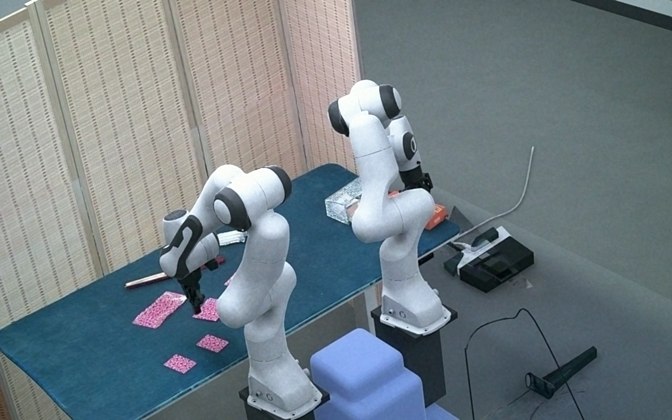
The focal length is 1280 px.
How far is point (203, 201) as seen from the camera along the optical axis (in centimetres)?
337.8

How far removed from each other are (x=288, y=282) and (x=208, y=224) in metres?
0.276

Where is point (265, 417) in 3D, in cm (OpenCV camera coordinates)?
(-19.9, 58.4, 361.6)

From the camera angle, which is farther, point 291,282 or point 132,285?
point 132,285

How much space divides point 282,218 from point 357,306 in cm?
140.3

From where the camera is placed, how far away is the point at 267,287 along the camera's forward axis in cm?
337.2

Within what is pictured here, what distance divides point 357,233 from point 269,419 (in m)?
0.580

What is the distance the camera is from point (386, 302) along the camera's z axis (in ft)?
12.578

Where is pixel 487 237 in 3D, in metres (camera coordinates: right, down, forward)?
(0.655, 0.119, 5.534)

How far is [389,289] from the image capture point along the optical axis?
3811 mm

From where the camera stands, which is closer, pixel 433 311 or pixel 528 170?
pixel 433 311

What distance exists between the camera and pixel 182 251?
3.472 metres

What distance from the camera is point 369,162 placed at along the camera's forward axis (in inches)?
143.95

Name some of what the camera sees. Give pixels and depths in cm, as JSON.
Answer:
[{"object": "pink speckled rectangle", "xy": [146, 320], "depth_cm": 403.3}, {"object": "pink speckled card", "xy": [184, 364], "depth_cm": 381.9}, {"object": "black rectangular case", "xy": [489, 273], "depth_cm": 532.6}, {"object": "long dark red bar", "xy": [161, 276], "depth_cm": 420.8}]

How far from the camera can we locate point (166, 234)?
142.75 inches

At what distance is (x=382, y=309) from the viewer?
3.855 meters

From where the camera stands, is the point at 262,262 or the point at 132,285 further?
the point at 132,285

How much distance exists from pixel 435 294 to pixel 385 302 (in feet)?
0.500
